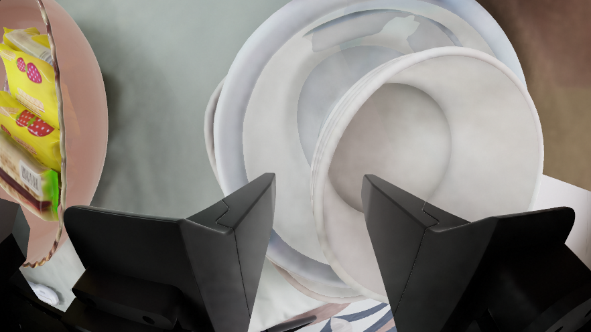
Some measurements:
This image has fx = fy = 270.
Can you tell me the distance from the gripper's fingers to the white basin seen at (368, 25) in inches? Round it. about 4 in
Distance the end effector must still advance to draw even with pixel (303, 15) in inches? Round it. about 1 in
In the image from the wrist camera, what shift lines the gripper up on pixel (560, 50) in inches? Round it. right by 5 in, then up by 3 in
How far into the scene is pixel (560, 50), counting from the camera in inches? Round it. about 4 in
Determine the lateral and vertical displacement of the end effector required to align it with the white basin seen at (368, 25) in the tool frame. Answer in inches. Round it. right by 1 in, then up by 3 in
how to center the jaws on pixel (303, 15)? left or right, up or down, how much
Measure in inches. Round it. left by 0 in, then up by 3 in
